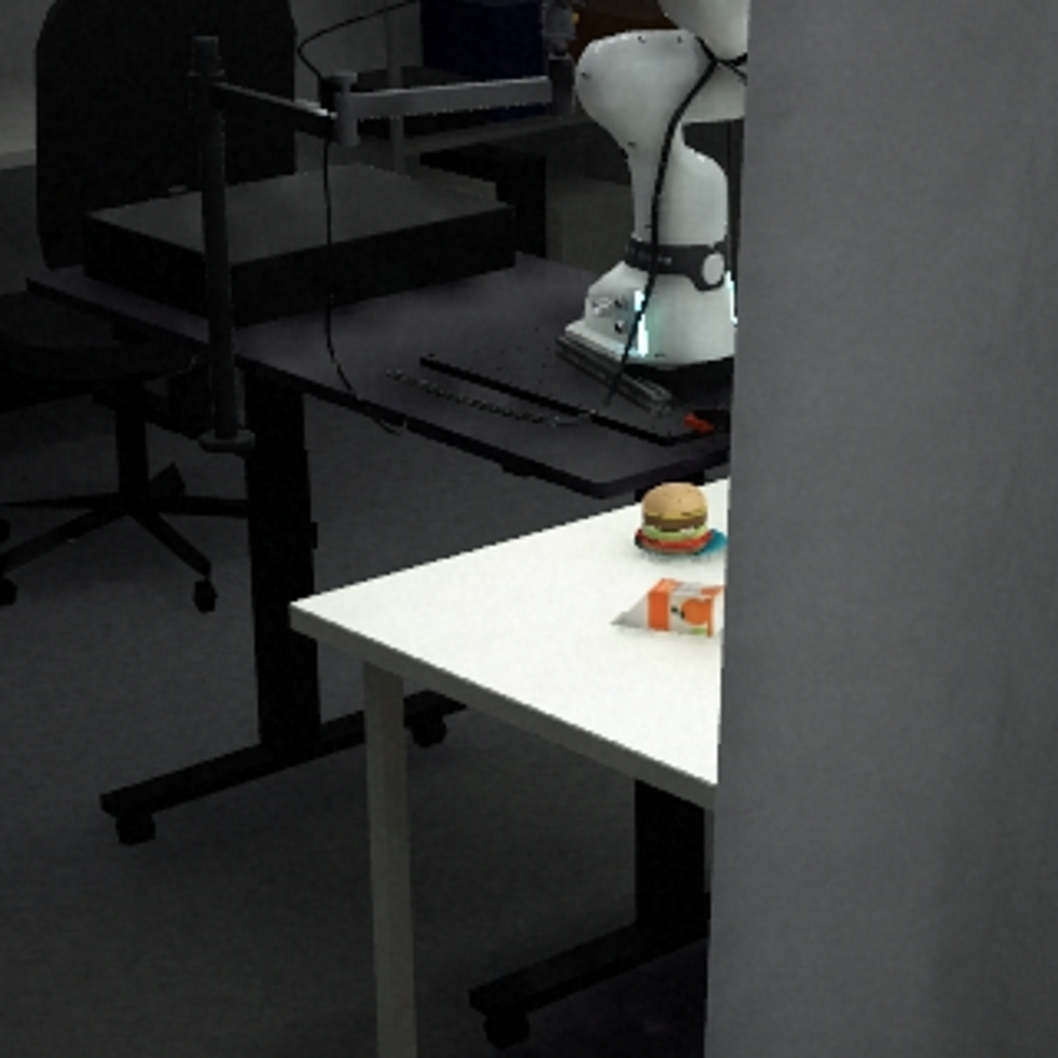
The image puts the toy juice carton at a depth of 2.95m.
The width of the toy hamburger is 0.07m.
